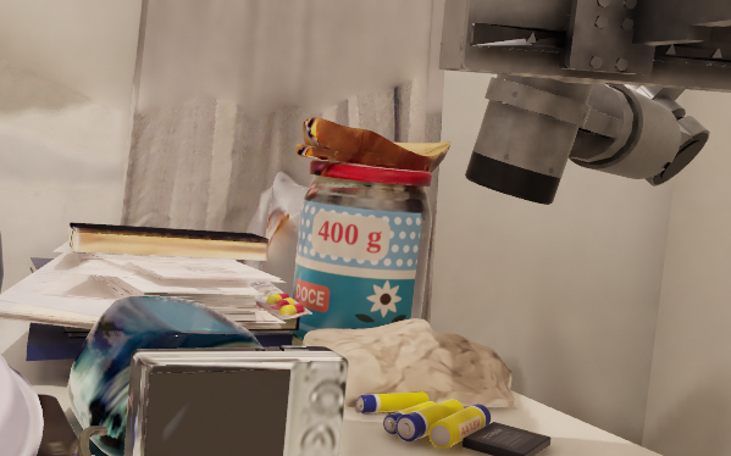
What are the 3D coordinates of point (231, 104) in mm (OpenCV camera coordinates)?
(-116, -107, 731)

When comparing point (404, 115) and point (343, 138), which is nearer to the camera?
point (343, 138)

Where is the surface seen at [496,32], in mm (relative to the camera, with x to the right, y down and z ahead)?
(42, -62, 272)

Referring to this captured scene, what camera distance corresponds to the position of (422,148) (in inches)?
25.15

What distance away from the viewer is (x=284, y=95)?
73.6cm

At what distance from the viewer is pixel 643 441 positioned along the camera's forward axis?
3.807ft

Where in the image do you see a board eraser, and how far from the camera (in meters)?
(249,244), 0.626 meters

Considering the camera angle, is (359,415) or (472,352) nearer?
(359,415)

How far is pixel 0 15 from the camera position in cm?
68.1

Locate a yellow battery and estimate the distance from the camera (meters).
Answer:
[420, 398], 0.486 meters

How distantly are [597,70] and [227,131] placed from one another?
19.92 inches

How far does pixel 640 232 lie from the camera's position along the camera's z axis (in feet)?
3.66

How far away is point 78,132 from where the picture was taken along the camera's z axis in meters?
0.72

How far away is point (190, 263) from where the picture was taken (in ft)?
1.79

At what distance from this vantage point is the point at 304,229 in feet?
1.95

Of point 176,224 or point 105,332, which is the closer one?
point 105,332

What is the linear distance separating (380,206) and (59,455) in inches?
11.85

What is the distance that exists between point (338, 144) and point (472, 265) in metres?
0.43

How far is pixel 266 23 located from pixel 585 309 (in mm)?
569
